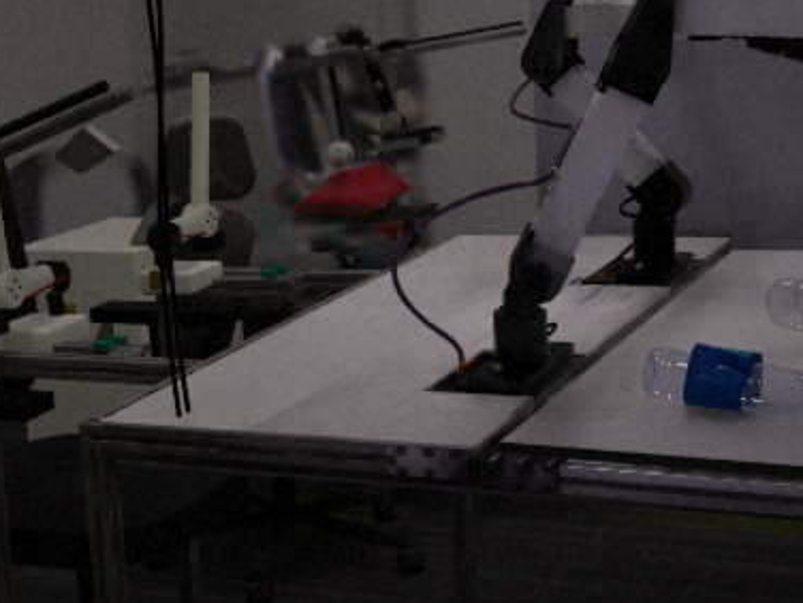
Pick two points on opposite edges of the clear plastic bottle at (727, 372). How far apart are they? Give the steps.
Physical size ≈ 6.8 cm
Opposite edges: (722, 410), (732, 348)
Size in the image = sqrt((732 - 722)^2 + (410 - 348)^2) = 63 px
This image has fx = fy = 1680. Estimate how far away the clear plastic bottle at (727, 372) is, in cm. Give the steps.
Distance = focal length * physical size / size in the image = 1680 * 6.8 / 63 = 181.3 cm
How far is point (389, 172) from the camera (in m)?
3.745
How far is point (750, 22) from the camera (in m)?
1.844
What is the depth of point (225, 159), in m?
3.678
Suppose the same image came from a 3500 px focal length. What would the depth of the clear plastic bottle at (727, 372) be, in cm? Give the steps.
Distance = focal length * physical size / size in the image = 3500 * 6.8 / 63 = 377.8 cm
